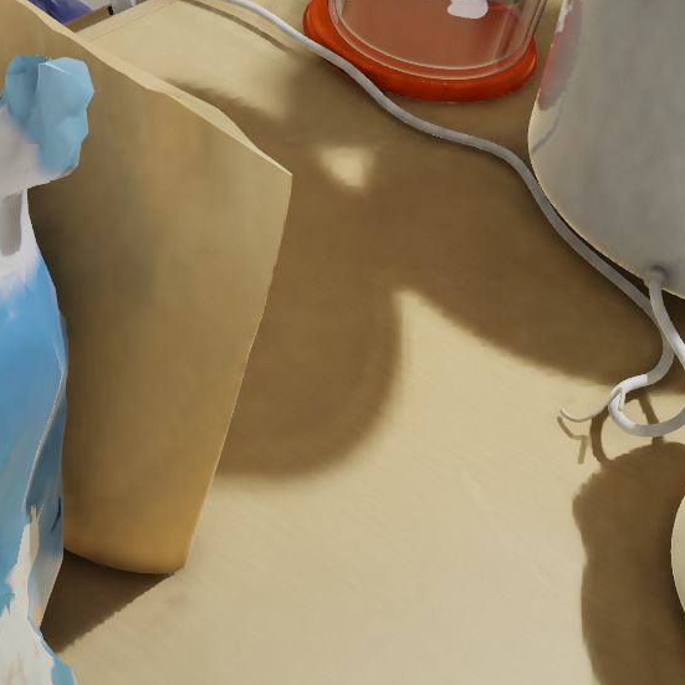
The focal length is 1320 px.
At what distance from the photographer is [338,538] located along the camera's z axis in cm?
56.2

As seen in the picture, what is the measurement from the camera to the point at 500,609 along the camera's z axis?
1.796ft

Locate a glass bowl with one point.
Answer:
(399, 8)

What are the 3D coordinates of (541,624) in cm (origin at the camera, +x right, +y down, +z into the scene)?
(8.2, 11.6, 54.5)

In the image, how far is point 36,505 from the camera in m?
0.429

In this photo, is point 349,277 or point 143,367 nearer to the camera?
point 143,367

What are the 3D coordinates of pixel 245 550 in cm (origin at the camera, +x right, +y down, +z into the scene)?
(-4.0, 8.6, 54.9)

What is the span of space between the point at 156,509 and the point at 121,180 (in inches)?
5.32

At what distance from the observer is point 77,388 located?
474mm

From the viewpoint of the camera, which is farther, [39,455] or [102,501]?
[102,501]

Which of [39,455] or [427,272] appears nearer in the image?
[39,455]

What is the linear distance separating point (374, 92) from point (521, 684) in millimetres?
422

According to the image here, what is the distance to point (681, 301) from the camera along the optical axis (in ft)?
2.373

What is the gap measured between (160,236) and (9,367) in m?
0.071

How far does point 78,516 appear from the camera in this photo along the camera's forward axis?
0.509 m

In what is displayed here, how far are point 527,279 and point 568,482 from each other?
0.483 ft

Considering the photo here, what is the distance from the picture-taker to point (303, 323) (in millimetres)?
660

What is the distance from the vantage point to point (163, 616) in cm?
51.9

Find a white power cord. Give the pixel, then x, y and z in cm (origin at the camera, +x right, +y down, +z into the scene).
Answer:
(670, 424), at (15.0, 3.8, 60.6)
